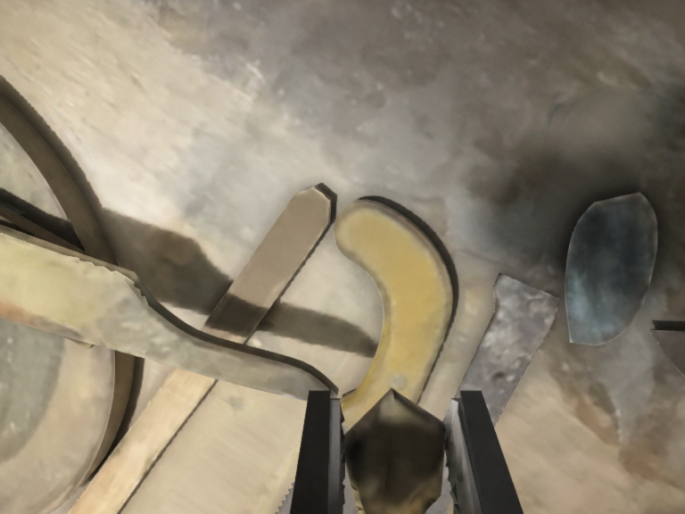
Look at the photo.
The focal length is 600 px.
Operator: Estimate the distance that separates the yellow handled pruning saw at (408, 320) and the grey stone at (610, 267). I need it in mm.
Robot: 123
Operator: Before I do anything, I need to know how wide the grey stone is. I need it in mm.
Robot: 50
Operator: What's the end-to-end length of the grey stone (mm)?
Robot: 90
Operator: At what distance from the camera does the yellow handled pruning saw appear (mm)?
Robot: 368
